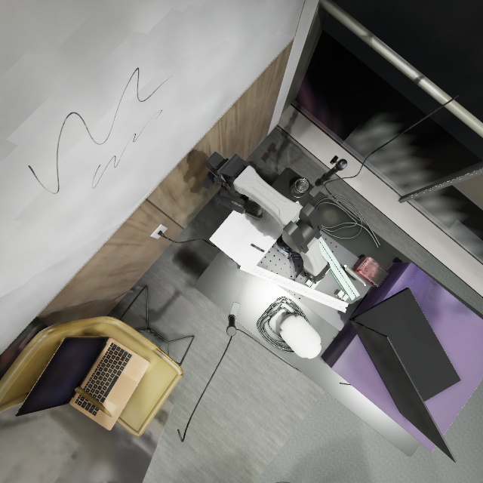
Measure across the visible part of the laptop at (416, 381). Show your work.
True size ≈ 24.5 cm
Edge pixels: (391, 396), (451, 363)
Apparent size = √((451 − 391)² + (396 − 363)²) = 68 px
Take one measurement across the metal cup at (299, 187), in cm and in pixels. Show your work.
True size ≈ 8.8 cm
Edge pixels: (292, 195), (307, 180)
Apparent size = √((307 − 292)² + (195 − 180)²) = 21 px
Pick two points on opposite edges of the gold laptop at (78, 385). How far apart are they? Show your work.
True size ≈ 35.8 cm
Edge pixels: (46, 365), (121, 413)
Apparent size = √((121 − 46)² + (413 − 365)²) = 89 px
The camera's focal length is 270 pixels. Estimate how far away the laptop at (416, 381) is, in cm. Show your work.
Depth = focal length × true size ÷ apparent size = 270 × 24.5 ÷ 68 = 97.3 cm
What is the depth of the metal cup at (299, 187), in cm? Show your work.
Depth = focal length × true size ÷ apparent size = 270 × 8.8 ÷ 21 = 113.1 cm
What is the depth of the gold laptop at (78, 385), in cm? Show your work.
Depth = focal length × true size ÷ apparent size = 270 × 35.8 ÷ 89 = 108.6 cm
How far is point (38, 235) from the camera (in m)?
0.685
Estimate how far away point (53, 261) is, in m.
0.832
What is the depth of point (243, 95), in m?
1.133
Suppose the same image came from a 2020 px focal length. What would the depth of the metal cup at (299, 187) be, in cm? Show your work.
Depth = focal length × true size ÷ apparent size = 2020 × 8.8 ÷ 21 = 846.5 cm
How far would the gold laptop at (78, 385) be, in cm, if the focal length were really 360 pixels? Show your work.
Depth = focal length × true size ÷ apparent size = 360 × 35.8 ÷ 89 = 144.8 cm
